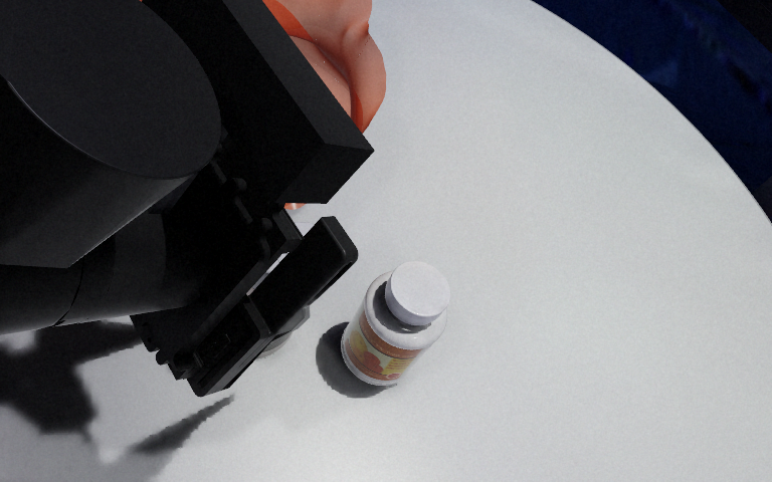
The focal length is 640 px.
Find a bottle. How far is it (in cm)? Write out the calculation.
Position in the image: (389, 362)
Edge pixels: (356, 310), (422, 356)
Apparent size = sqrt((422 - 356)^2 + (356 - 310)^2) = 80 px
True size: about 5.3 cm
Depth = focal length * true size / apparent size = 640 * 5.3 / 80 = 42.4 cm
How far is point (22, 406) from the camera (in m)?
0.38
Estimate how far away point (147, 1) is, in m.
0.21
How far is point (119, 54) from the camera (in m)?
0.15
